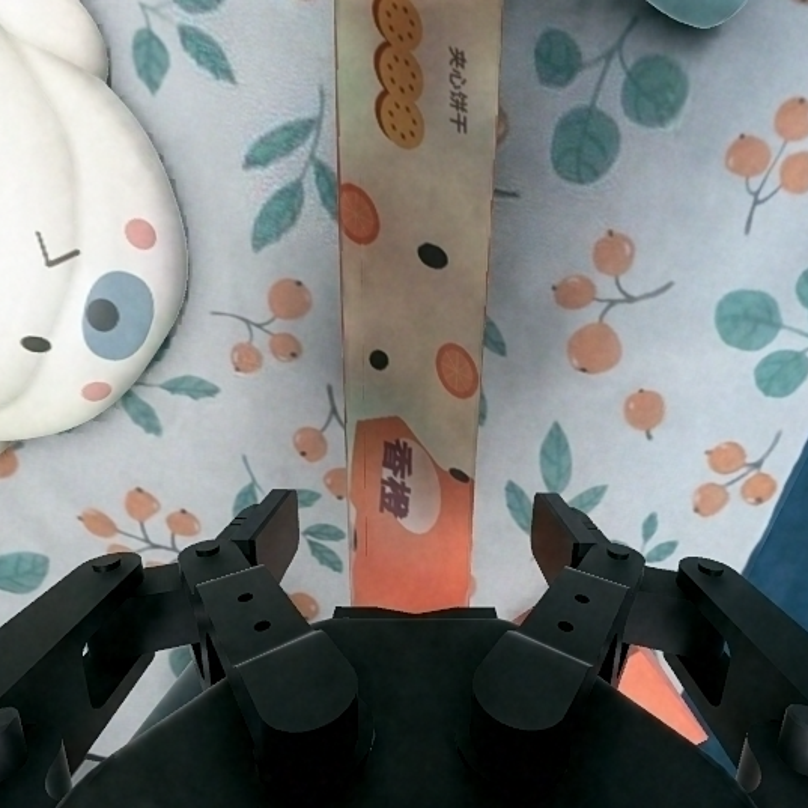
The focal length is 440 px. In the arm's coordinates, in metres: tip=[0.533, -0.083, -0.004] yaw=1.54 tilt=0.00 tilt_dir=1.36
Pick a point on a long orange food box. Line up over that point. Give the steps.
Long orange food box: at (400, 98)
Where the gripper would land: (416, 496)
Offset right in the picture ≈ -0.007 m
Offset up in the picture ≈ 0.129 m
Picture right, in the arm's axes = (cos(yaw), sin(yaw)) = (cos(1.54), sin(1.54)) = (0.031, 1.000)
Picture up, in the arm's axes = (-sin(yaw), cos(yaw)) = (-1.000, 0.031)
Move = offset right · picture right + offset up · picture up = -0.007 · (0.031, 1.000) + 0.129 · (-1.000, 0.031) = (-0.129, -0.003) m
Goal = tip + move = (0.533, -0.083) + (-0.129, -0.003) = (0.404, -0.086) m
Length of the move = √((-0.129)² + (-0.003)²) = 0.129 m
Lined up before the move (within 0.02 m)? 0.129 ≥ 0.02, so no
